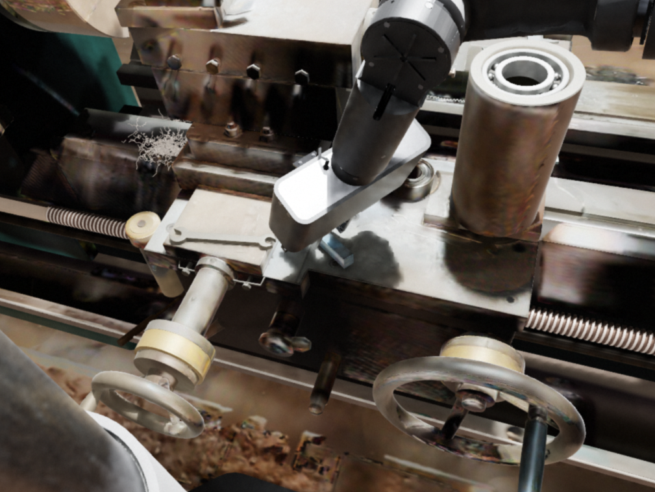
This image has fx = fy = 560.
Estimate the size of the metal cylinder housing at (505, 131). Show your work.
Actual size ≈ 18.8 cm
Opposite edges: (470, 230), (539, 41)
Apparent size = √((539 - 470)² + (230 - 41)²) = 201 px
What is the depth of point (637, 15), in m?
0.288
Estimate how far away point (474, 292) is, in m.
0.569
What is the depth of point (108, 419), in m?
0.412
